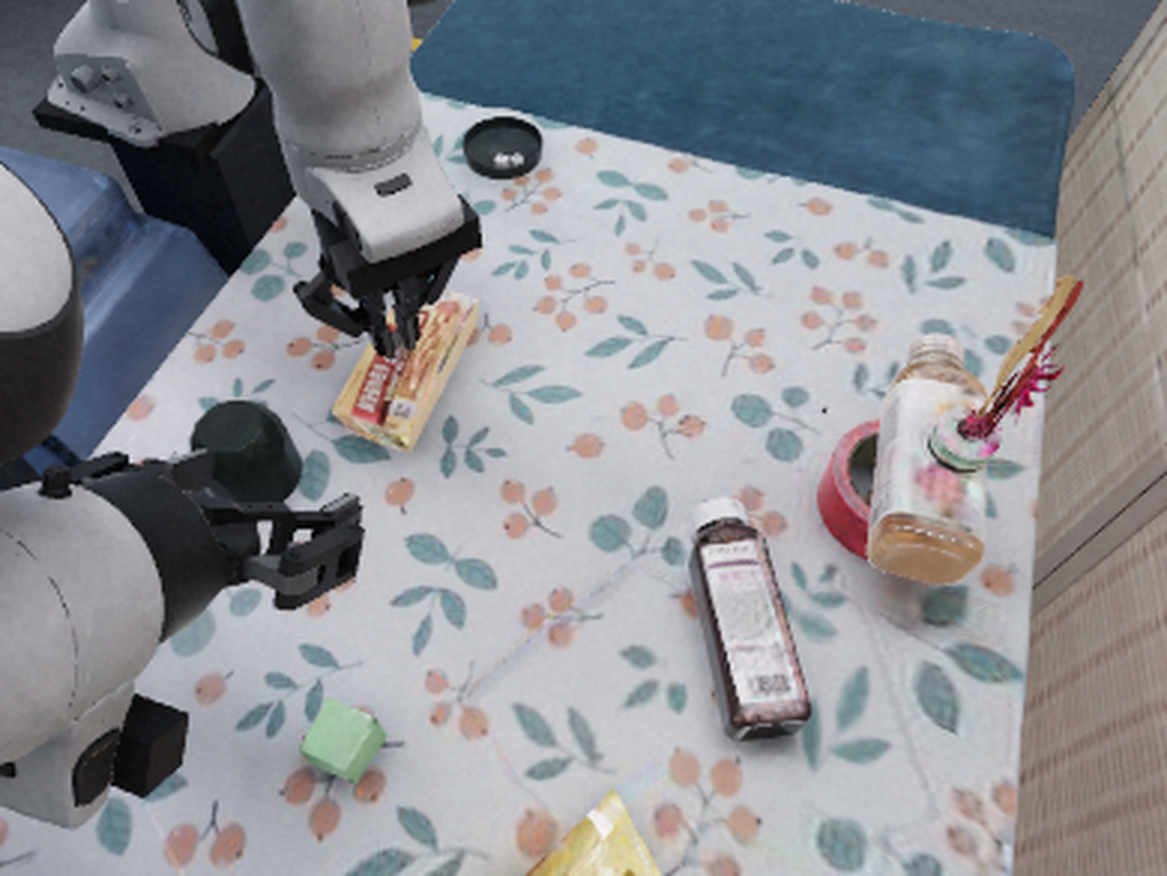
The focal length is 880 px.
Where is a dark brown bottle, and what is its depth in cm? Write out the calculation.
Location: (734, 632)
Edge pixels: (723, 517), (771, 738)
Size in pixels = √((771 - 723)² + (738 - 517)²) = 226 px
True size ≈ 14.8 cm
Distance from the camera = focal length × true size / size in pixels = 880 × 14.8 / 226 = 57.6 cm
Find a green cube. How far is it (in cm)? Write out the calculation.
Location: (348, 739)
Edge pixels: (327, 770), (359, 712)
Size in pixels = √((359 - 327)² + (770 - 712)²) = 66 px
True size ≈ 3.9 cm
Distance from the camera = focal length × true size / size in pixels = 880 × 3.9 / 66 = 52.0 cm
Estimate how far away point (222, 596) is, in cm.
64.9
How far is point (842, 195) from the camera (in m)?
0.87
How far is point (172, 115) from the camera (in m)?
0.91
